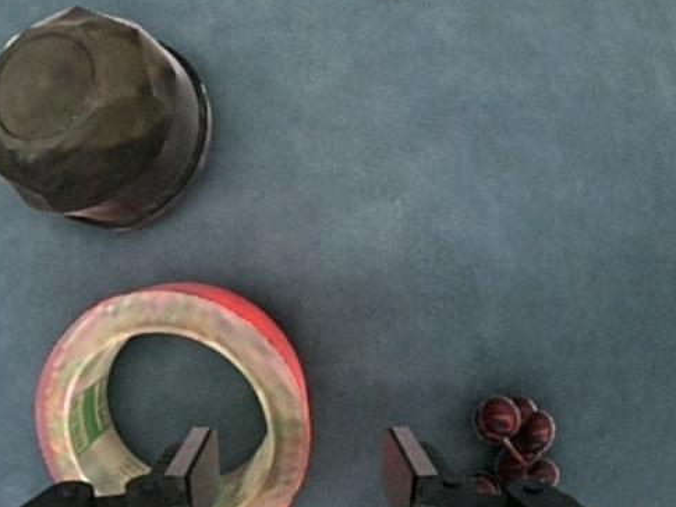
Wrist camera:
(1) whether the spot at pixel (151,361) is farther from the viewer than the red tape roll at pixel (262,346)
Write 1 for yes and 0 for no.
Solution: 1
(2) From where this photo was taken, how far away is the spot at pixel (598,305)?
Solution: The depth is 216 mm.
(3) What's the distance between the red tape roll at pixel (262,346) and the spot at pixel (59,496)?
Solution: Around 85 mm.
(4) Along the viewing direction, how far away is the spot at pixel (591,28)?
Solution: It's 216 mm away.
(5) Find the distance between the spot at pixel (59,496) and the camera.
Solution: The depth is 85 mm.
